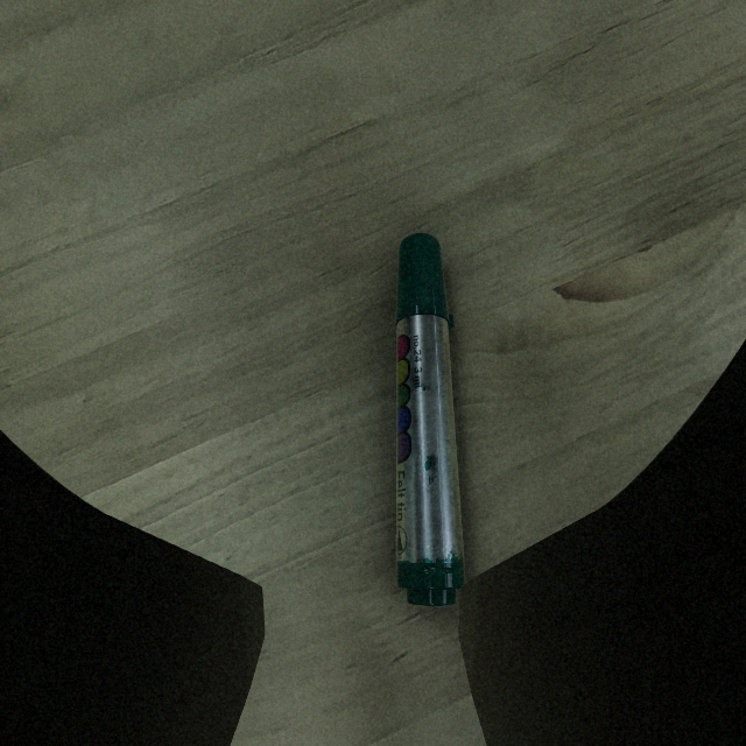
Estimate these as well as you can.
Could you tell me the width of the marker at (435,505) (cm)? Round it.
It's about 2cm across.
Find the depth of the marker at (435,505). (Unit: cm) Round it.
Roughly 14cm from the viewpoint.
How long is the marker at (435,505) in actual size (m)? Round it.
around 0.09m
